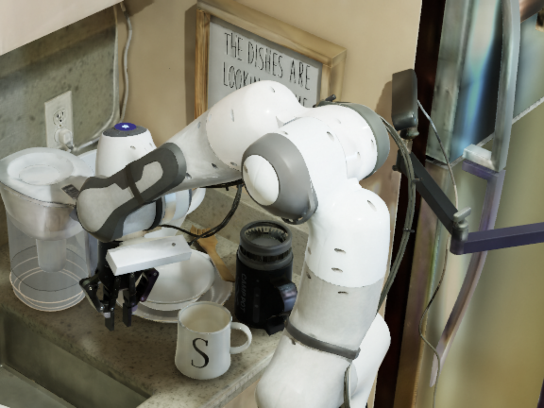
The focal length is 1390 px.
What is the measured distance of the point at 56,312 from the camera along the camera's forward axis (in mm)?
2557

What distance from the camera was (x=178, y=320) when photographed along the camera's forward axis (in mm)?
2392

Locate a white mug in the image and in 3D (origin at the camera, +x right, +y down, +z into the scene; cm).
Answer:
(212,319), at (-10.6, 20.4, 245.4)

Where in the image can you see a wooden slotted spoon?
[217, 261]

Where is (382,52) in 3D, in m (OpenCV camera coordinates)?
(0.187, -0.258, 2.369)

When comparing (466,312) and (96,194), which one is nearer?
(96,194)

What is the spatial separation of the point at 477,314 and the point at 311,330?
101.4 cm

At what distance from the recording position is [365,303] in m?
1.85

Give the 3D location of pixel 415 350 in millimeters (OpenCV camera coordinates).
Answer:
(275, 282, 2674)

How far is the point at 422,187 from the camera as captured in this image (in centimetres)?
223.1

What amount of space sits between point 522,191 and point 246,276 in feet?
2.05

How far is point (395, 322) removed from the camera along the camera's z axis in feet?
8.80

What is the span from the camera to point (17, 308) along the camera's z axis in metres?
2.56

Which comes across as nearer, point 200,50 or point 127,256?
point 127,256

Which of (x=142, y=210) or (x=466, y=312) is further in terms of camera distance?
(x=466, y=312)

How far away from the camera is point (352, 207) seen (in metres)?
1.79

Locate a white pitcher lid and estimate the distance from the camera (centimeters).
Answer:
[41, 178], 247.6 centimeters

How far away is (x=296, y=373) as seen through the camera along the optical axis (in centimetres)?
187.9

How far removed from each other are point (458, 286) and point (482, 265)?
4.86 inches

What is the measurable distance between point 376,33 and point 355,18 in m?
0.05

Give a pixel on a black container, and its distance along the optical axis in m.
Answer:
[260,277], 2.478 m
